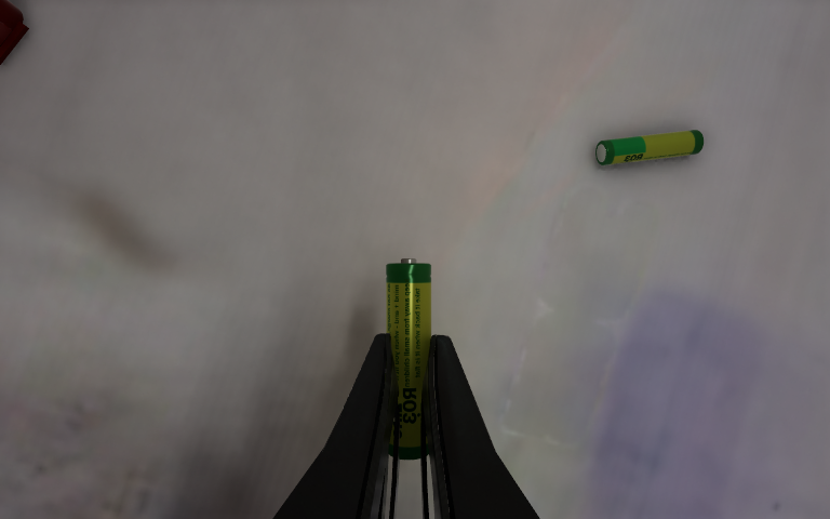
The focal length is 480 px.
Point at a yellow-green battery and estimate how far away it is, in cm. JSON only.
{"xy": [685, 144], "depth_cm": 19.6}
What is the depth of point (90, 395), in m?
0.176
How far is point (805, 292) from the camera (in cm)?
20.9
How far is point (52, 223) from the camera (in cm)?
17.8
